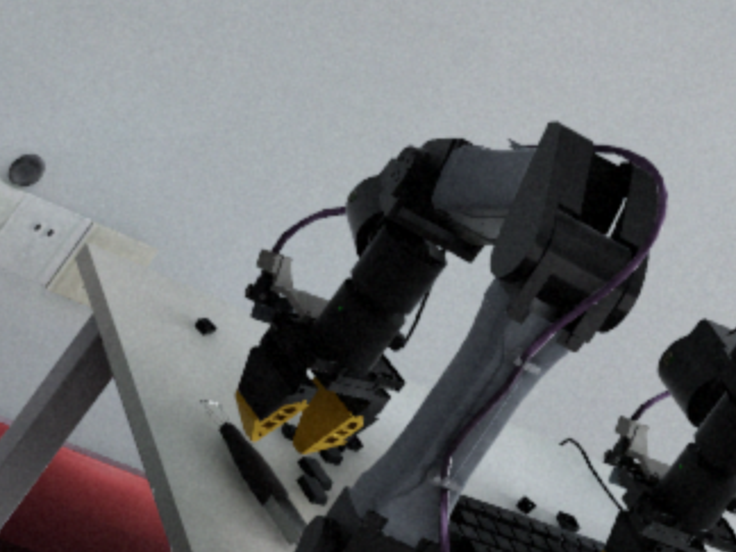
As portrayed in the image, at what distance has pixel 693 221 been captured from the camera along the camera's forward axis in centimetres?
479.5

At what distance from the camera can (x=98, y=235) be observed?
15.017 feet

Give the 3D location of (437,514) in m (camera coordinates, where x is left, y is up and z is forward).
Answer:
(-0.049, -0.169, 3.170)

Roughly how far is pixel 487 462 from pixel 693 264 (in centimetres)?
109.4

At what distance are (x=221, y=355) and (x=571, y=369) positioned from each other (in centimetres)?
128.9

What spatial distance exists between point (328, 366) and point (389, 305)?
0.066m

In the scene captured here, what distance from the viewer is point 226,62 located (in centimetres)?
450.0

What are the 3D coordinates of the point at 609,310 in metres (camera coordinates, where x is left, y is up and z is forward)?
(-0.169, -0.024, 3.127)

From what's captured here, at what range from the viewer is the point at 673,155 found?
186.32 inches

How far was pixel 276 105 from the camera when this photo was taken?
14.927ft

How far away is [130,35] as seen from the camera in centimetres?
444.8

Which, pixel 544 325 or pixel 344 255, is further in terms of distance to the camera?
pixel 344 255

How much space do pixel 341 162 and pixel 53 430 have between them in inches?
38.70

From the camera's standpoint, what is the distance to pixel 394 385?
3.434 metres

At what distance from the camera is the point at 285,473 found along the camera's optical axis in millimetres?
3528
